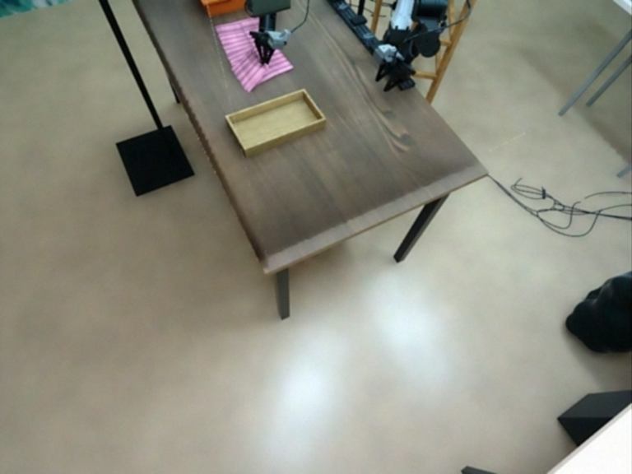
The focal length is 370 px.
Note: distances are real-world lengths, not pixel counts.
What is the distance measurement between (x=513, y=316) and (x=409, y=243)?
658 mm

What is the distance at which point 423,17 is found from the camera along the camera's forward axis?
3.368 feet

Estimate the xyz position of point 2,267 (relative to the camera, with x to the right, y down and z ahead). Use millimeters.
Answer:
(-1514, 149, 1767)

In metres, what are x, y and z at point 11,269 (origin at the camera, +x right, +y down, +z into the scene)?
(-1.469, 0.157, 1.765)

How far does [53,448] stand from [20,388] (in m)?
0.301

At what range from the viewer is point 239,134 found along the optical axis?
123.3 centimetres

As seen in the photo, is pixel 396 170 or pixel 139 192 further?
pixel 139 192

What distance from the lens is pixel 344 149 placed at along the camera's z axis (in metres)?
1.236

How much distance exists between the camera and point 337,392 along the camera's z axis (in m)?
1.603

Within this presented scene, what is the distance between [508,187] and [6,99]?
3.082 m

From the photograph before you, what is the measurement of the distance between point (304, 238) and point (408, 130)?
1.860 feet

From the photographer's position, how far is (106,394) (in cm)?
154.7

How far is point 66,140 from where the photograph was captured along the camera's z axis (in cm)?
212.8

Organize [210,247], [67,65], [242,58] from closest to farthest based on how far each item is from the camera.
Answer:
[242,58] → [210,247] → [67,65]

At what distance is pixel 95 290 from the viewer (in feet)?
5.715

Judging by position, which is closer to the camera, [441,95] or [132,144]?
[132,144]

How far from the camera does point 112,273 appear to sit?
1785 mm

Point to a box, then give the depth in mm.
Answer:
(253,131), 1243 mm
